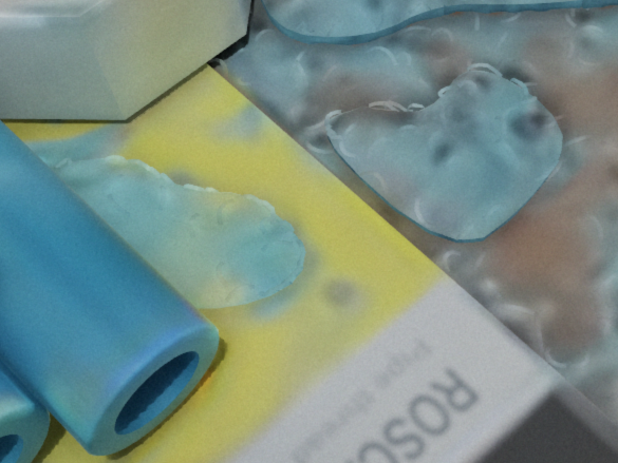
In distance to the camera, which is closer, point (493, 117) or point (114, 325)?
point (114, 325)

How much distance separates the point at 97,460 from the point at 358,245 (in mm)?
45

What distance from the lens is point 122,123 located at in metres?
0.154

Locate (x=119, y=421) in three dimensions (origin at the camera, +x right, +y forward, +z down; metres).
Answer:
(-0.023, 0.123, 0.023)

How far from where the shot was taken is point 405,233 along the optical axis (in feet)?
0.465

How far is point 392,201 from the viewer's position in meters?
0.142

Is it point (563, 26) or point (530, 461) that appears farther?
point (563, 26)

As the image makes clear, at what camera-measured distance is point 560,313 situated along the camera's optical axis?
133 millimetres

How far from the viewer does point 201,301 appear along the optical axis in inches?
5.38

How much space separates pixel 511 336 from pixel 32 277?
0.061 metres

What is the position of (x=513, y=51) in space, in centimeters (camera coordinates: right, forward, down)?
(3.2, 15.5, -2.8)

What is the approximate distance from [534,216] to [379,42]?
0.039 metres

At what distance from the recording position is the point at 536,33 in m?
0.156

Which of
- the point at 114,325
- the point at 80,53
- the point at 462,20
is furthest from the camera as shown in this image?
the point at 462,20

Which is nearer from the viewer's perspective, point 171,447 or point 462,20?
point 171,447

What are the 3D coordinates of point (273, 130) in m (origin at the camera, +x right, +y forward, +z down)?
(-0.005, 0.150, -0.015)

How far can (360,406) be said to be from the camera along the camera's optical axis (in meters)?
0.128

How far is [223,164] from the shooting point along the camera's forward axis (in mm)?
148

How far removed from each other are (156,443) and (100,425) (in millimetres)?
18

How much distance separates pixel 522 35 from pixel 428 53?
0.015 meters

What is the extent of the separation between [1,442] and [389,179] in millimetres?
62

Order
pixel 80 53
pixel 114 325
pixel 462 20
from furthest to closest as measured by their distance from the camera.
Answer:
1. pixel 462 20
2. pixel 80 53
3. pixel 114 325

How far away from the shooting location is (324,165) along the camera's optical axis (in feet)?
0.488
